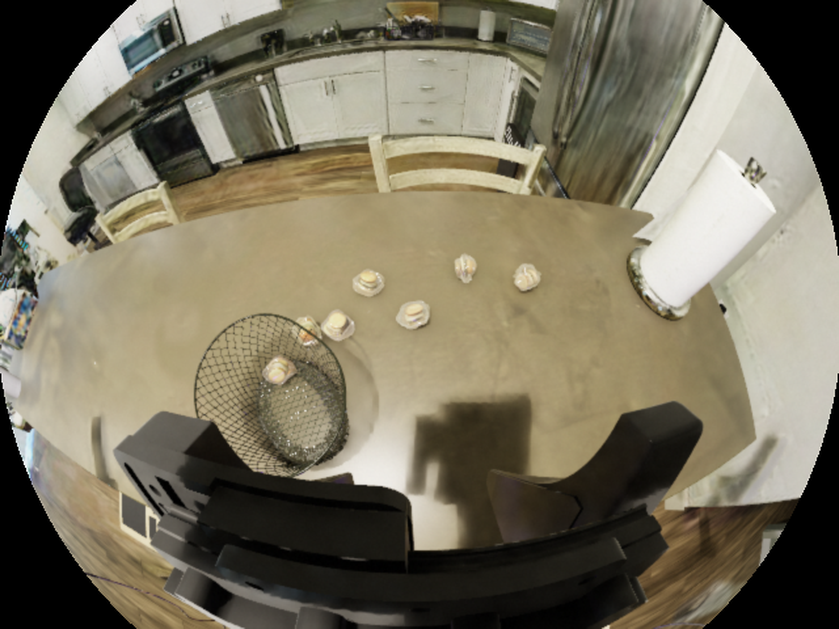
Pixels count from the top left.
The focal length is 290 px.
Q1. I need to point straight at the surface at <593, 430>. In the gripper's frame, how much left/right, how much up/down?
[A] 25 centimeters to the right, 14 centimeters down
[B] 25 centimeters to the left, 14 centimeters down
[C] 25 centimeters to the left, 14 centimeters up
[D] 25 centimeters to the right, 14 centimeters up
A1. A

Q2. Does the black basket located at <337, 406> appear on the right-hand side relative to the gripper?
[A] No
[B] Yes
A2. A

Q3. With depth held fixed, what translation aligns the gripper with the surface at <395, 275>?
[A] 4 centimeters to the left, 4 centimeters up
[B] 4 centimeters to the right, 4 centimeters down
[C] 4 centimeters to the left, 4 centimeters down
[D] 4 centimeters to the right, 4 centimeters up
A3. A

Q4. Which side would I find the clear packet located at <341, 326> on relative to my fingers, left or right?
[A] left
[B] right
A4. A

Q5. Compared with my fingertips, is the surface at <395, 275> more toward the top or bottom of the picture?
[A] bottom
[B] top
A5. B

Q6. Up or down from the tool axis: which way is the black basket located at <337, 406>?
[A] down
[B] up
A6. A

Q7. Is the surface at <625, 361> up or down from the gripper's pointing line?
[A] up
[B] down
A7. B

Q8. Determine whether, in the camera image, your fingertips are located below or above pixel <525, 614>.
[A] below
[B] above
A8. B

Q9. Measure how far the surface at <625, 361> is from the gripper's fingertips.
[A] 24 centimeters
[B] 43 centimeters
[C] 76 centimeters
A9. B

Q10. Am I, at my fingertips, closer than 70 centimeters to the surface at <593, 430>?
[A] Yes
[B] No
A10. A

